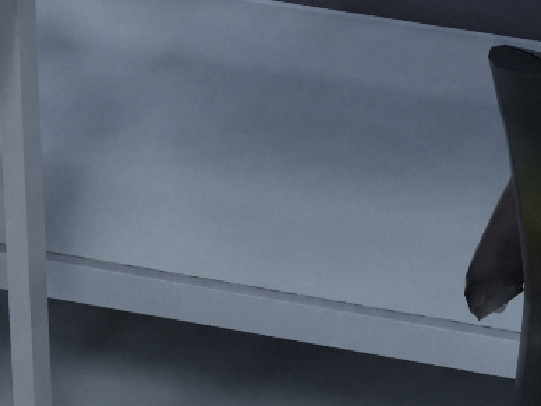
Find the depth of the point at (x=84, y=242). Answer in m.
Roughly 4.52m.

What's the depth to the point at (x=240, y=165), in m?
4.65m.

Is it more than 10m from the camera to the point at (x=3, y=230)? Reply YES or NO.
NO.

From where this photo was taken, how far away is the point at (x=239, y=161), in m?
I'd estimate 4.66m.

